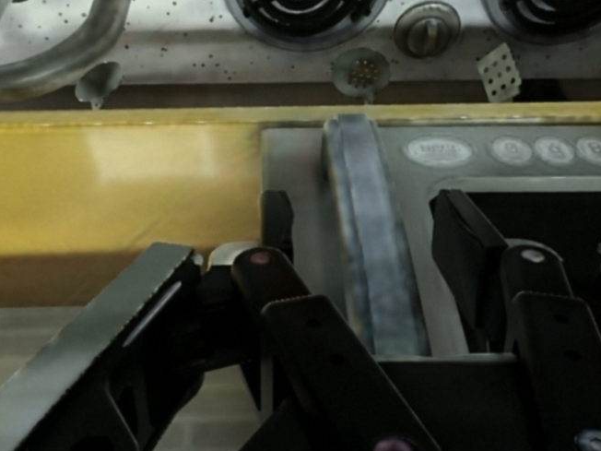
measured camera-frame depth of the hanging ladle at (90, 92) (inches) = 16.4
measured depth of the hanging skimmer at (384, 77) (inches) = 16.6
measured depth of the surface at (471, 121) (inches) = 9.5
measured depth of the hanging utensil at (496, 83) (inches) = 16.7
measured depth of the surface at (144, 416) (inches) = 4.2
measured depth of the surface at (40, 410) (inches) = 3.2
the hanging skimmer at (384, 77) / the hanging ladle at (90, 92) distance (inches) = 8.4
